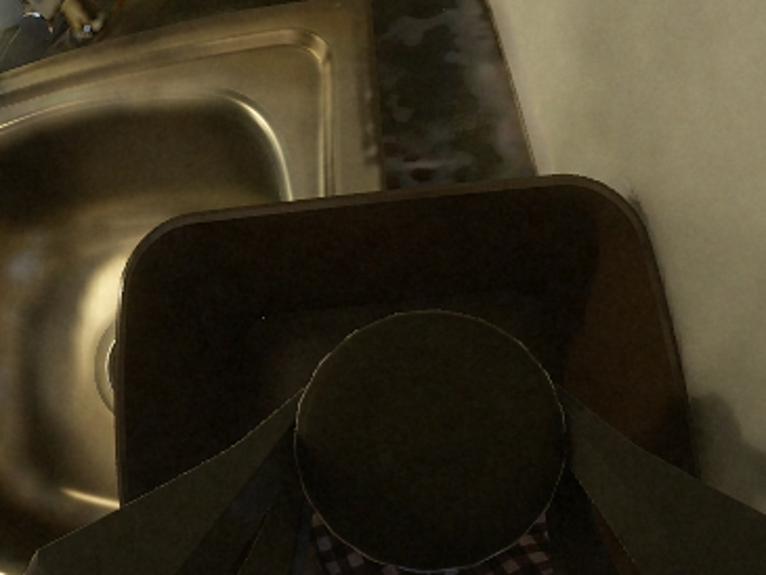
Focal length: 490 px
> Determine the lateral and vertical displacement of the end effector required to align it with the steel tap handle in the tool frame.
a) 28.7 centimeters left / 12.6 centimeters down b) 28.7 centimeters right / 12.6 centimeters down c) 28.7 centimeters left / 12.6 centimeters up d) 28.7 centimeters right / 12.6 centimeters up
c)
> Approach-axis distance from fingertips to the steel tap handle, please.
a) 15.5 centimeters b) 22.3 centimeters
b)
